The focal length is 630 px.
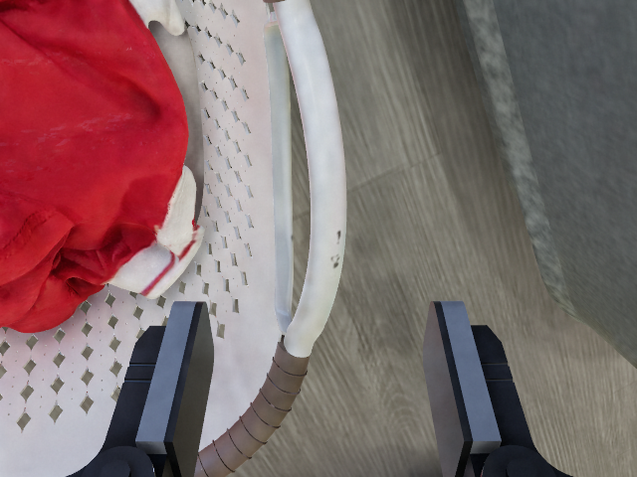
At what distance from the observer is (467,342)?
0.419 feet

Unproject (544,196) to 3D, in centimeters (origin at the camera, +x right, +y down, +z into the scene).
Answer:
(8.7, -1.6, 24.0)

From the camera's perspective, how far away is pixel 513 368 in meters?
0.473

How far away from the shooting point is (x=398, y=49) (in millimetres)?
332

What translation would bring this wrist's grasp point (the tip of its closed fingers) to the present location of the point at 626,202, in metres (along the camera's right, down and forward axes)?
(0.091, -0.034, 0.043)

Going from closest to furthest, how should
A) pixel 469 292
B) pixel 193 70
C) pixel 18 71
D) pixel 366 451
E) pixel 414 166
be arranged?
pixel 18 71
pixel 193 70
pixel 414 166
pixel 469 292
pixel 366 451

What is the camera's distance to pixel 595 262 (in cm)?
22.8

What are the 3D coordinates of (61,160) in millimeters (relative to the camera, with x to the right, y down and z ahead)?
(-101, -31, 246)

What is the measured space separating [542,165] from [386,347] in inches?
8.90

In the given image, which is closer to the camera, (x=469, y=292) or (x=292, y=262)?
(x=292, y=262)

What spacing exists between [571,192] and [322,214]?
0.099 meters

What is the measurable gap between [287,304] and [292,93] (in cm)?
14.9

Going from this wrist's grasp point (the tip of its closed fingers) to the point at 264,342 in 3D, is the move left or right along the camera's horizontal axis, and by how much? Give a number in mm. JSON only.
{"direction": "left", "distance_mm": 20}

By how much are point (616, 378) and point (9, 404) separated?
45.5 centimetres

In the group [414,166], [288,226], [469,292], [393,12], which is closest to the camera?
[288,226]

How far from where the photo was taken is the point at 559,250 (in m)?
0.254

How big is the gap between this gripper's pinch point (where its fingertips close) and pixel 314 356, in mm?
274

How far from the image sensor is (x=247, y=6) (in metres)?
0.184

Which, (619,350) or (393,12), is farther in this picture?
(393,12)

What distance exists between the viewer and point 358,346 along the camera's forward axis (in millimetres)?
419

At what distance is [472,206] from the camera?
393mm

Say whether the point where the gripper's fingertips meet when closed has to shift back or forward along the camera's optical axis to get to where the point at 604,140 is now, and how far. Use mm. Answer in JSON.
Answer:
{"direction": "forward", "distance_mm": 37}

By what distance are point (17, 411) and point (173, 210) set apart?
103mm

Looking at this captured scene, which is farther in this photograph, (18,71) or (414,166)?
(414,166)

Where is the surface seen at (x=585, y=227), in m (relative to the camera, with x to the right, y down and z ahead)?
(0.094, -0.004, 0.220)

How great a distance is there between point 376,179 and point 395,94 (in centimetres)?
5.0

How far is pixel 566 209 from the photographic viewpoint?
227 mm
